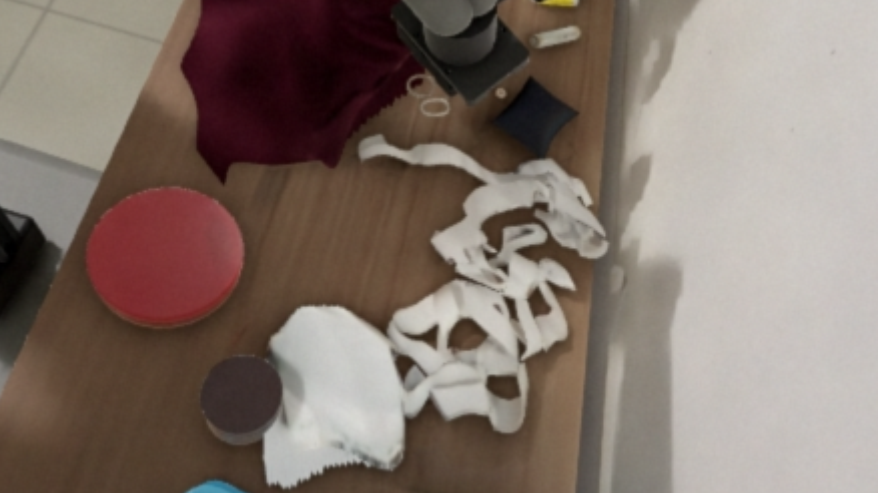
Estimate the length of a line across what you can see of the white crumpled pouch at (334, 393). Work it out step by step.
Actual span ≈ 12.0 cm
Edge pixels: (334, 306), (334, 462)
Apparent span = 462 - 306 = 156 px
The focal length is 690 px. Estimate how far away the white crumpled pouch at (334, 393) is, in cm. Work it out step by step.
Depth = focal length · actual span / apparent span = 690 · 12.0 / 156 = 53.1 cm
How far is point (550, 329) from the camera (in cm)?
62.2
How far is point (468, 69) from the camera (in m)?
0.546
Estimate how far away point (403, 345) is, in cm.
57.7
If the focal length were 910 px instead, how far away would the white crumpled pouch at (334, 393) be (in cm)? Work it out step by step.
Depth = focal length · actual span / apparent span = 910 · 12.0 / 156 = 70.0 cm
